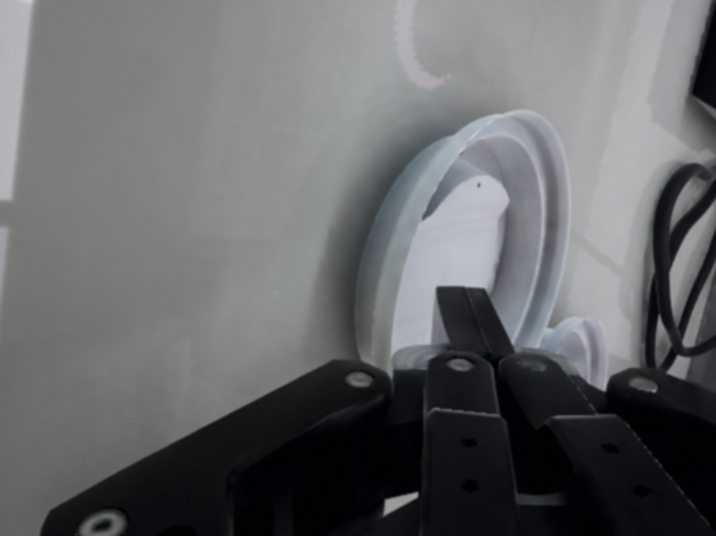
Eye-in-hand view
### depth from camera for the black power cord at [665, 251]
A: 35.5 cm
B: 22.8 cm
A: 35.5 cm

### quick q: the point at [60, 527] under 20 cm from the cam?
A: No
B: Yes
B: Yes

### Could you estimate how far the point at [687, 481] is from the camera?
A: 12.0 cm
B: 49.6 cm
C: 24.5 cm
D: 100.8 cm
A: 12.0 cm

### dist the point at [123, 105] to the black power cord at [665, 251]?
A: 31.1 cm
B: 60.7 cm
A: 31.1 cm

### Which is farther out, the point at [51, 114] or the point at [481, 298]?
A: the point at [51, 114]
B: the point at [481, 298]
B: the point at [481, 298]

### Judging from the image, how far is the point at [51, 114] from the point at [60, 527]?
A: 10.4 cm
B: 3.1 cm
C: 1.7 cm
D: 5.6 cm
D: 5.6 cm

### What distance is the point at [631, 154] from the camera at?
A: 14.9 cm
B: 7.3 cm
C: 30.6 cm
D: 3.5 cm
C: 30.6 cm

